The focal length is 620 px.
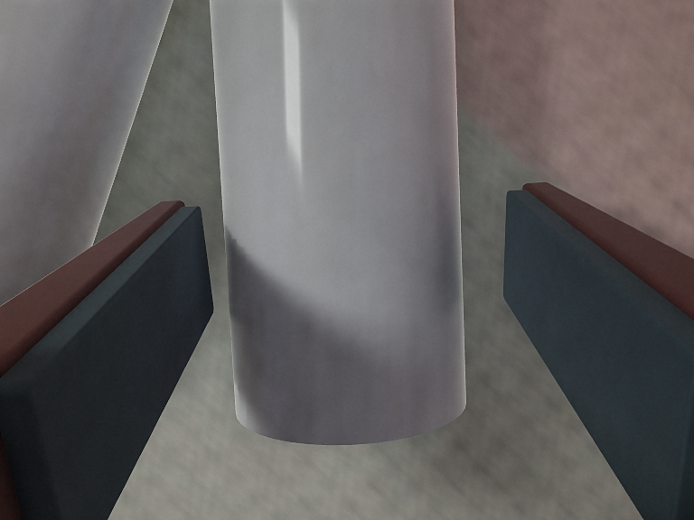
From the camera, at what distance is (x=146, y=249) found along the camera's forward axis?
8.0 centimetres

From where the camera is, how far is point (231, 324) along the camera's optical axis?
102 millimetres

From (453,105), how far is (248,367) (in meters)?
0.053

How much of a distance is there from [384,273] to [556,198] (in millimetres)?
28

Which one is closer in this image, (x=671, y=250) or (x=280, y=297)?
(x=671, y=250)

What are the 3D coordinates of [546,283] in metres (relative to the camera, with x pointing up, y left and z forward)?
(-0.003, -0.027, 0.083)

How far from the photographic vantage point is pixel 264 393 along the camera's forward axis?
0.095m

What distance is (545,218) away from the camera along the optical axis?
8.5 centimetres

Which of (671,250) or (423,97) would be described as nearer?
(671,250)

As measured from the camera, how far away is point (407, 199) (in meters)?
0.090

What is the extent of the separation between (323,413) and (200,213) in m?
0.039

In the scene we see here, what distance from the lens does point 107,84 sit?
10.2 cm

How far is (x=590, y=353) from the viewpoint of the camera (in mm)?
68

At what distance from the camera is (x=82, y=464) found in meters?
0.056

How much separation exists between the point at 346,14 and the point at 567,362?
5.5 cm

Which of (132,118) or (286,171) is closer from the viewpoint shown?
(286,171)

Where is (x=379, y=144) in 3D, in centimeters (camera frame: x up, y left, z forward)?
(1.6, -0.5, 8.8)

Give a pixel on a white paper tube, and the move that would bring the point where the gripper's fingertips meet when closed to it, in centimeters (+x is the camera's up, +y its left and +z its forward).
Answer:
(287, 88), offset (2.2, 1.0, -2.2)
